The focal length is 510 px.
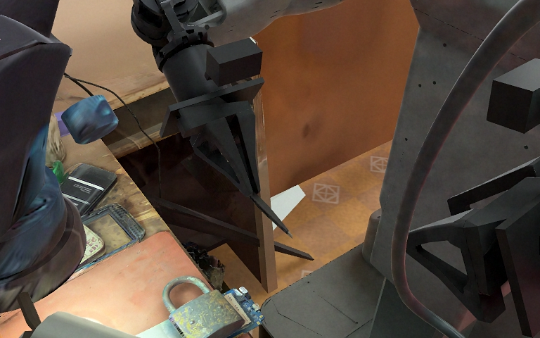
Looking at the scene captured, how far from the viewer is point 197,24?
1.726ft

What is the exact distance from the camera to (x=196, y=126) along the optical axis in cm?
46.9

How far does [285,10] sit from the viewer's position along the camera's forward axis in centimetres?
63.5

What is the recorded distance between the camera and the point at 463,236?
0.29m

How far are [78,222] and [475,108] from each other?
402 millimetres

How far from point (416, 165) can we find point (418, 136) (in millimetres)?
464

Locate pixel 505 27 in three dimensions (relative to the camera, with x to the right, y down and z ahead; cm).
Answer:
(4.9, -2.9, 10.6)

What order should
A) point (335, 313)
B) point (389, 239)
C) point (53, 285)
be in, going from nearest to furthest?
point (53, 285) → point (389, 239) → point (335, 313)

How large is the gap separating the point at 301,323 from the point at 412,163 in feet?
1.56

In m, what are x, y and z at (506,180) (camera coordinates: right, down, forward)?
(0.160, 0.008, 0.344)

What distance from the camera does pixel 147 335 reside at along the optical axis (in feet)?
1.47

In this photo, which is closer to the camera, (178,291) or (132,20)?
(178,291)

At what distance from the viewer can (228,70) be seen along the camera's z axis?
0.42m

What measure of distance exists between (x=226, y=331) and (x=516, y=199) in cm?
26.0

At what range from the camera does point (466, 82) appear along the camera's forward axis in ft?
0.43

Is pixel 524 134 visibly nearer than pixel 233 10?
Yes

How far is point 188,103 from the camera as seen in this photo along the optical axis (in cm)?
47.3
